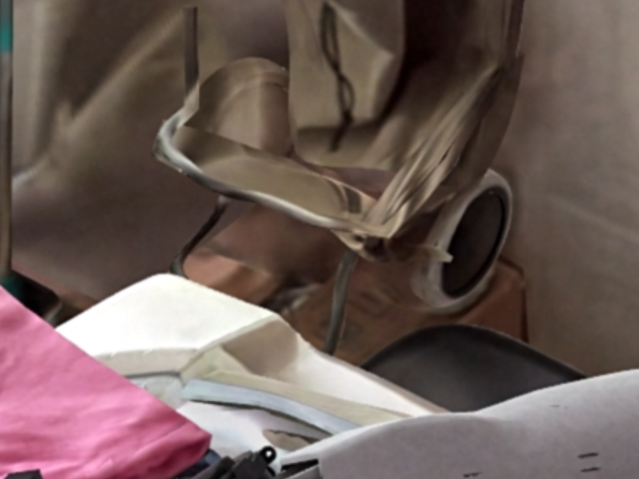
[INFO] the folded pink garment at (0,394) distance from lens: 11 ft
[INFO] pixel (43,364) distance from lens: 11 ft
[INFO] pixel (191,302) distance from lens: 12 ft
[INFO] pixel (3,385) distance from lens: 11 ft
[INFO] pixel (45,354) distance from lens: 11 ft
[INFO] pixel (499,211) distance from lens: 14 ft
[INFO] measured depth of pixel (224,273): 14 ft
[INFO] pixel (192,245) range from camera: 14 ft
